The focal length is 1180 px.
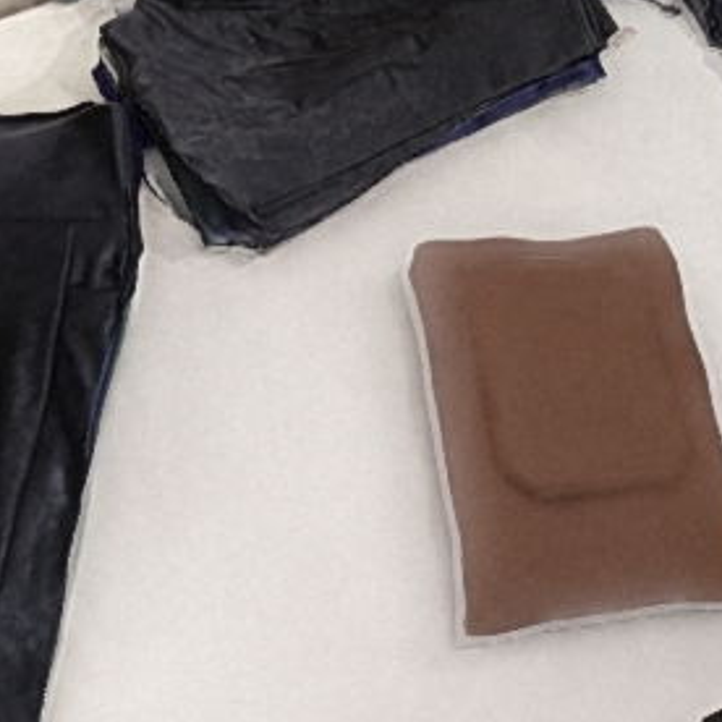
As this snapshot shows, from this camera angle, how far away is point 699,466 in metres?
0.768

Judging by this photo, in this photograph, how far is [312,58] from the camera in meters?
0.870

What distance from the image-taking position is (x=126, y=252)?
2.620ft

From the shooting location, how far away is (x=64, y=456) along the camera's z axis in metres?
0.730

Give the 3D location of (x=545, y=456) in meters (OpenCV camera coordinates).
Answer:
(0.118, 0.060, 0.751)

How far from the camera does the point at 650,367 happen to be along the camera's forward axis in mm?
788

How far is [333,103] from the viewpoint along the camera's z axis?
0.853m

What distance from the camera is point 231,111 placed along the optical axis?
83.6cm

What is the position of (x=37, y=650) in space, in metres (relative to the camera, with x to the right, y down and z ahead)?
(-0.176, 0.158, 0.698)

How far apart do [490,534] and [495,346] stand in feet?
0.412

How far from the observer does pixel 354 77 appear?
0.860 metres

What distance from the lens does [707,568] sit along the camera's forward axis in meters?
0.746

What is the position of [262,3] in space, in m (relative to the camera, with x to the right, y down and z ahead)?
(-0.076, -0.278, 0.908)
